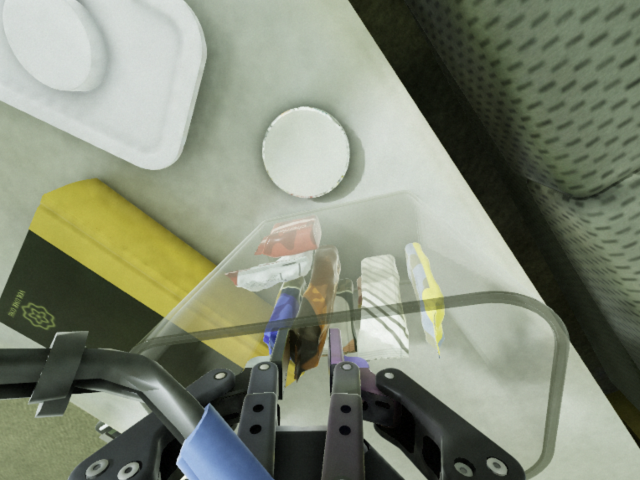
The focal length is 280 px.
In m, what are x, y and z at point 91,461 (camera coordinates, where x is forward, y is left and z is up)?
(0.085, 0.069, -0.067)

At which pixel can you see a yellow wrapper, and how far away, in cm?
(435, 323), 16.2 cm

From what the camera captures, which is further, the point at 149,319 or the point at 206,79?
the point at 149,319

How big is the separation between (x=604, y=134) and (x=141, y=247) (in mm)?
402

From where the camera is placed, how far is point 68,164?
23.7 cm

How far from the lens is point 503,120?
0.976 ft

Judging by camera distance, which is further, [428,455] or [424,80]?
[424,80]

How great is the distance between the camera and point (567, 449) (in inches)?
13.23

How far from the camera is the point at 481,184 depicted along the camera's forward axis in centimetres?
64.4

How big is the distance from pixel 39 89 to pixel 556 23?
0.363 meters

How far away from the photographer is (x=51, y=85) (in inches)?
6.76

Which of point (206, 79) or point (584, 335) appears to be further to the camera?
point (584, 335)

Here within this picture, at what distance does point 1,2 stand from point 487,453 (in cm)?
32.5

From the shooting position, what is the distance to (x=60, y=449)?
52.84 inches

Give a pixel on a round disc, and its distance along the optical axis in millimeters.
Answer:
(292, 144), 203 millimeters

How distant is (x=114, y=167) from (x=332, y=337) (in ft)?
0.737

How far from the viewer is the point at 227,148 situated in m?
0.219

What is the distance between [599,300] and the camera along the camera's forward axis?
16.76 inches

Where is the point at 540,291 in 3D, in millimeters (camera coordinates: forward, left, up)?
(749, -584, -137)
